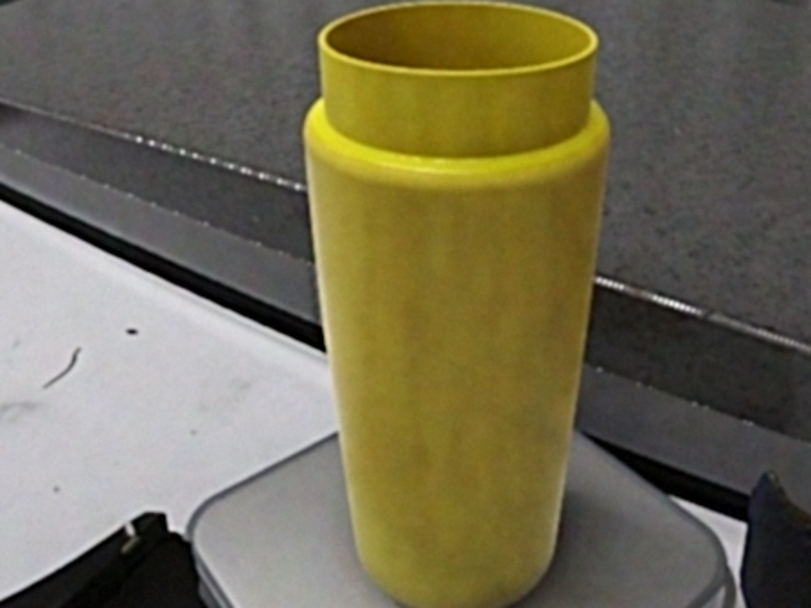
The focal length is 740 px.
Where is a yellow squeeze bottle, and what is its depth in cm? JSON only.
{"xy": [452, 103], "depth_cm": 12.1}
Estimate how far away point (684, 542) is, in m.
0.229
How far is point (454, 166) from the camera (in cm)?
12.6
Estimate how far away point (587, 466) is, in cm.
25.8
